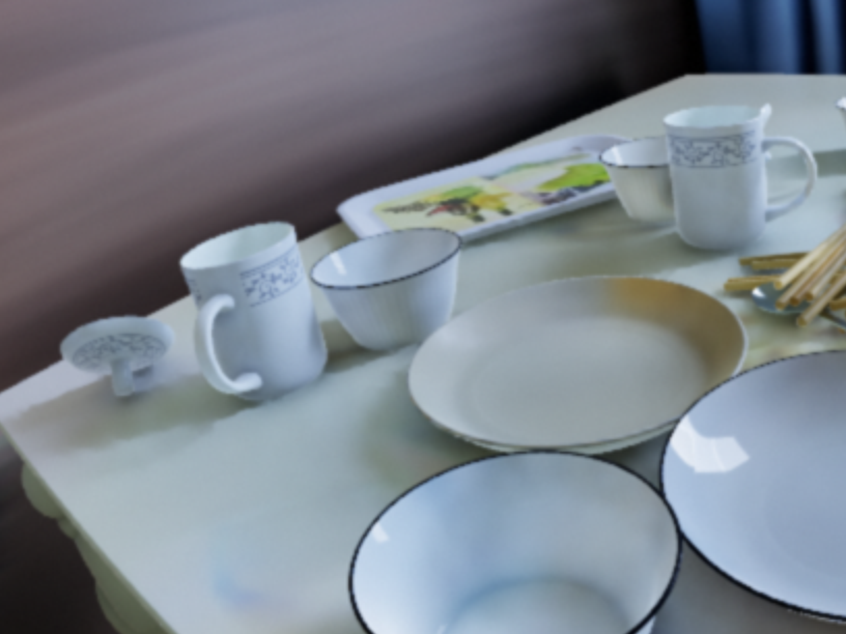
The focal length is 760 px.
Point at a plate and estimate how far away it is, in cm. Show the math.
Pixel: (465, 373)
Edges: (410, 364), (741, 364)
Size in the image = 741 - 410 = 331 px
Actual size ≈ 19.2 cm
Distance from the camera = focal length · actual size / size in the image = 760 · 19.2 / 331 = 44.1 cm
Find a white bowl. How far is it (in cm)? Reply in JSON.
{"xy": [548, 579], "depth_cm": 29.8}
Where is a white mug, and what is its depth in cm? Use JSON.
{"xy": [735, 170], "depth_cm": 54.5}
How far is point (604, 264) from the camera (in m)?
0.602
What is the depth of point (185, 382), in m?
0.559
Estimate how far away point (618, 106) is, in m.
1.185
